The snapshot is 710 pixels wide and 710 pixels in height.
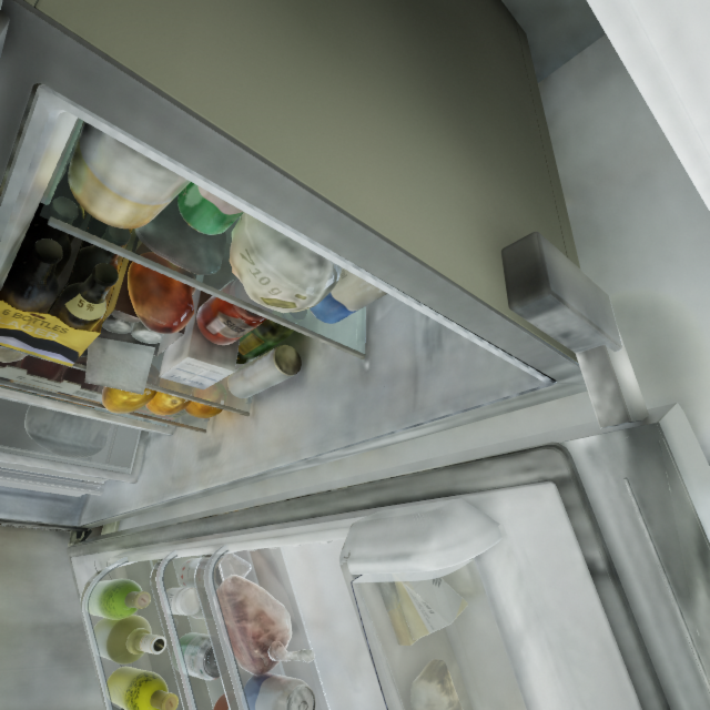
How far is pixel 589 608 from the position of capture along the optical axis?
42.6 cm

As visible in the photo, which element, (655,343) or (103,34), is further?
(655,343)

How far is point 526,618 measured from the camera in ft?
1.503

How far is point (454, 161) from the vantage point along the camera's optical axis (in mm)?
400

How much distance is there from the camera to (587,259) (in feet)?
2.076

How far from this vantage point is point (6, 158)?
0.243 m

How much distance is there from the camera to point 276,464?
2.559 ft

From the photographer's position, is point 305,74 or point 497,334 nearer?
point 305,74

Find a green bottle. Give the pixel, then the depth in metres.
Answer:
(124, 594), 0.922 metres

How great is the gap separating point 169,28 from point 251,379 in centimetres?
65.0

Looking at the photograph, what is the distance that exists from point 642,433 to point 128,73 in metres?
0.425

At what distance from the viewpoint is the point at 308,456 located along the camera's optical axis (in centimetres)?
72.4

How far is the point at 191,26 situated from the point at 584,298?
332 mm

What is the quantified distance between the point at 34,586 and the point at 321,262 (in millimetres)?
1588

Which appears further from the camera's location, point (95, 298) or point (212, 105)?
point (95, 298)

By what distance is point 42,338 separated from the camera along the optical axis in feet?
2.135

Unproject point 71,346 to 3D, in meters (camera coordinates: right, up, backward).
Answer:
(-0.390, 0.011, -0.667)

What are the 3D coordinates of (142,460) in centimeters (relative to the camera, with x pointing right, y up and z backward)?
(-56.0, -27.9, -128.0)
